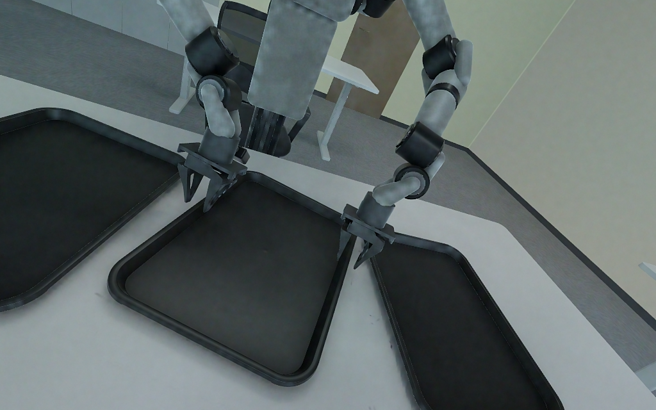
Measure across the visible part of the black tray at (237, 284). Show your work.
Physical span ≈ 30.6 cm
Edges: (167, 225), (334, 312)
Span in the image = √((334 − 167)² + (312 − 225)²) = 188 px
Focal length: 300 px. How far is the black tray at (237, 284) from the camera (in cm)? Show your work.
Distance = focal length × physical span / span in the image = 300 × 30.6 / 188 = 48.8 cm
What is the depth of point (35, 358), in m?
0.31
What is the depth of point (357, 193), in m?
0.88
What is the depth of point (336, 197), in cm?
81.1
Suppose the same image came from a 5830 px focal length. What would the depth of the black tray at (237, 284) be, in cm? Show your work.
Distance = focal length × physical span / span in the image = 5830 × 30.6 / 188 = 948.9 cm
